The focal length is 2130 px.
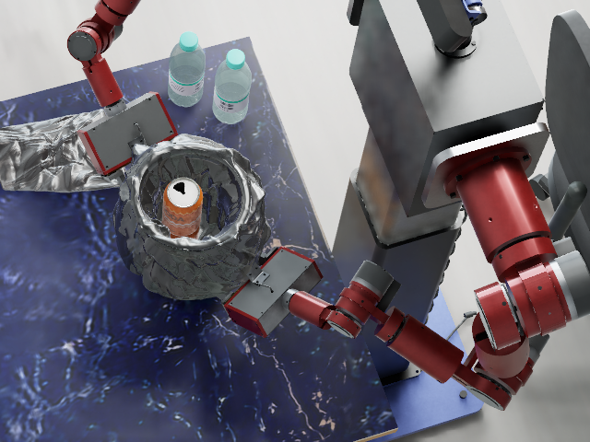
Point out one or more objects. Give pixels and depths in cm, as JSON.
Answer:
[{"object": "shiny grey bin bag", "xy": [245, 224], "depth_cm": 351.0}, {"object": "orange drink can", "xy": [185, 217], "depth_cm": 355.3}, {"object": "clear water bottle", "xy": [230, 107], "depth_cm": 378.8}]

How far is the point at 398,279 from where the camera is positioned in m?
3.927

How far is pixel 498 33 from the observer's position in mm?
3276

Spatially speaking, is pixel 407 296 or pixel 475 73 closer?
pixel 475 73

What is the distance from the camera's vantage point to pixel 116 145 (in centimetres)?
364.1

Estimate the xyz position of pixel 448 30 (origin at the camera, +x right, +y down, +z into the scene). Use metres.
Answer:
(0.222, -0.275, 3.078)

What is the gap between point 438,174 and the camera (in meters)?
3.249

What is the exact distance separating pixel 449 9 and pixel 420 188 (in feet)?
1.282

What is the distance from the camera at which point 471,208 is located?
3258 millimetres

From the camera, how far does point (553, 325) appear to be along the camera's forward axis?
3.189m

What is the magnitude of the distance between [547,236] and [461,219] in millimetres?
542

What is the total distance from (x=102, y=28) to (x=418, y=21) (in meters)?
0.637

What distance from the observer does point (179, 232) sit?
3.608 m

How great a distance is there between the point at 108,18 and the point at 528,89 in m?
0.780

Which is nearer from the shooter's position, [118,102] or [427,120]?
[427,120]

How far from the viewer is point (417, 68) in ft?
10.628

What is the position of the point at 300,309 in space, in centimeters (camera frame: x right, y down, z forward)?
(1.0, 14.6, 349.3)

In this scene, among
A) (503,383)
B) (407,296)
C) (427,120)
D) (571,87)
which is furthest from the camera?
(407,296)
